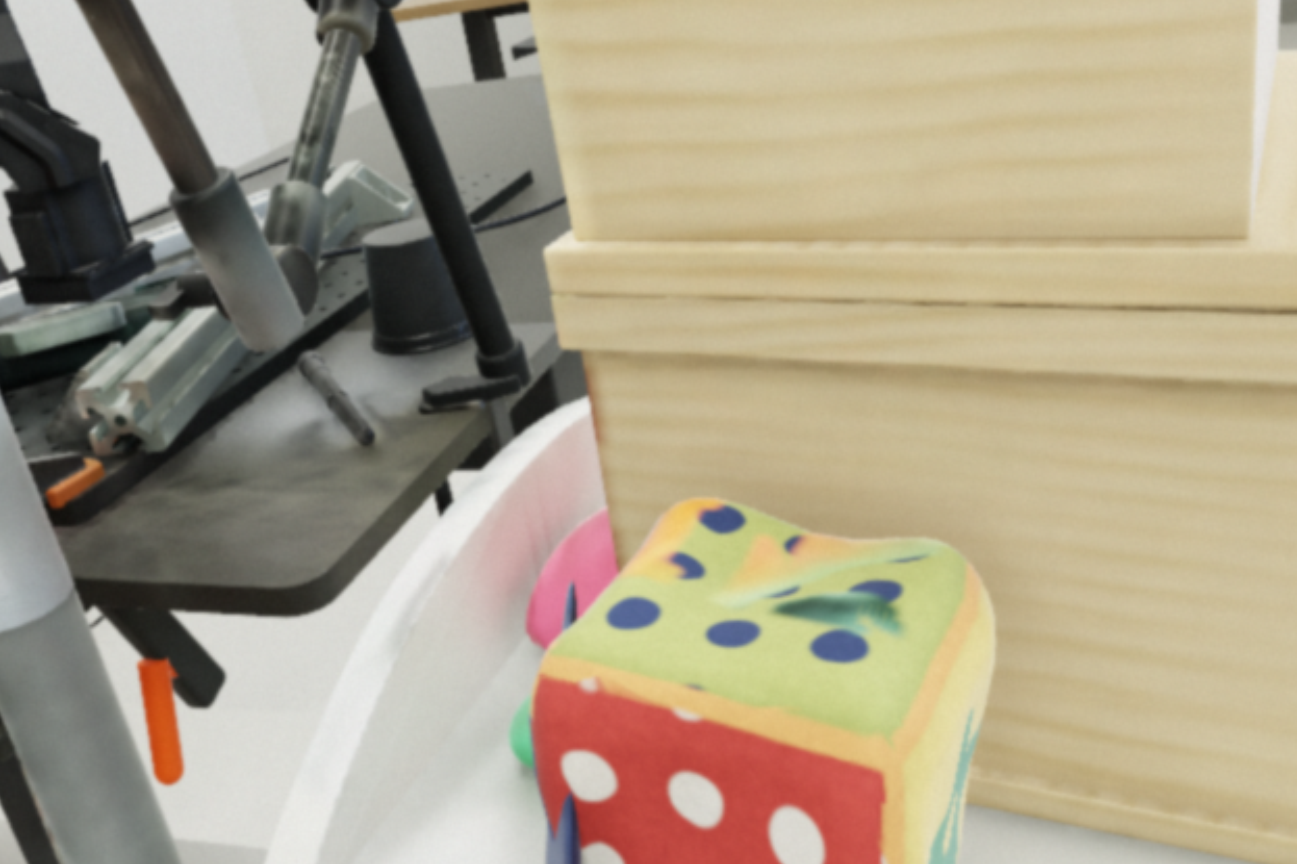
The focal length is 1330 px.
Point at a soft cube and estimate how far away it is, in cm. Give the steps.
Position in the image: (715, 700)
Edges: (533, 748), (967, 774)
Size in pixels = sqrt((967 - 533)^2 + (774 - 748)^2) = 435 px
Actual size ≈ 5.9 cm
Distance from the camera = focal length * actual size / size in pixels = 1330 * 5.9 / 435 = 18.0 cm
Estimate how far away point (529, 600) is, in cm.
31.9
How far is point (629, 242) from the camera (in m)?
0.23
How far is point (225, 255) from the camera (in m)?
0.46
